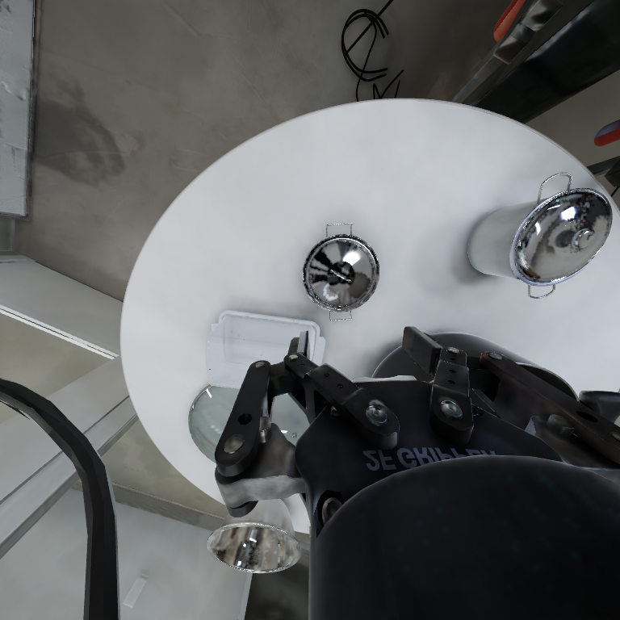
Judge whether the white rectangular container seen at (320, 343) lies more than 65cm away from the camera.
nope
The steel bowl seen at (249, 543) and the pot seen at (490, 259): which of them is farther from the lens?
the steel bowl
How far away from the viewer does the point at (550, 261) sit, in centimeters?
roughly 20.1cm
